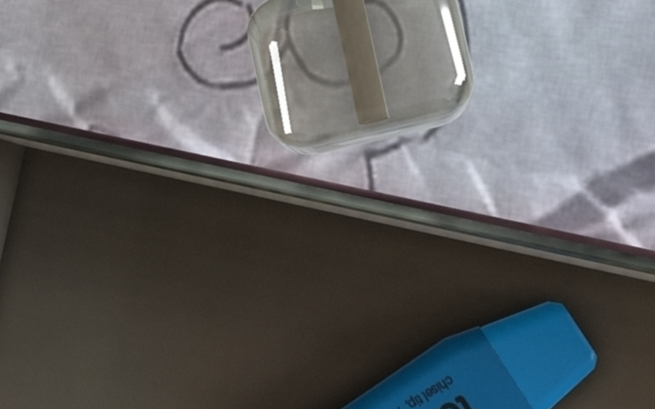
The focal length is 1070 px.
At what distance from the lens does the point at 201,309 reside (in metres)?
0.242

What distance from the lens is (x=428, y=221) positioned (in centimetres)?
18.1

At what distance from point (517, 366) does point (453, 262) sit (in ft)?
0.091

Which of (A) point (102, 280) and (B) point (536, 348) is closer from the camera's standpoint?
(B) point (536, 348)

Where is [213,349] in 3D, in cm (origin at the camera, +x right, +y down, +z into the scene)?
(-2.6, 3.3, 24.1)

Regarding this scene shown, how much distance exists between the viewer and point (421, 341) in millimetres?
237

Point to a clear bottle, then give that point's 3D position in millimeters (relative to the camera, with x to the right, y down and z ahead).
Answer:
[311, 59], at (-3, -29, 217)

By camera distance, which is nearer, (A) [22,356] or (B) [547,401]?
(B) [547,401]

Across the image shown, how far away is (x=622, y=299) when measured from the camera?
23.4cm

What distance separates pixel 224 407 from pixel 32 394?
4.6cm

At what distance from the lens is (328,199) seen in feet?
0.598

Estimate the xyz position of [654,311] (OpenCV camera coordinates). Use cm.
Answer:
(7.0, 2.3, 23.3)

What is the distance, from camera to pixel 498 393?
22.3 cm

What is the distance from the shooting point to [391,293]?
9.38 inches

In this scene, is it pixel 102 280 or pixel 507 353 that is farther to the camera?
pixel 102 280

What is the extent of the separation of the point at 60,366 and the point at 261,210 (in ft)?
0.195

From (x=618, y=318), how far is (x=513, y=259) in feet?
0.084

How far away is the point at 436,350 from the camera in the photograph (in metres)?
0.226
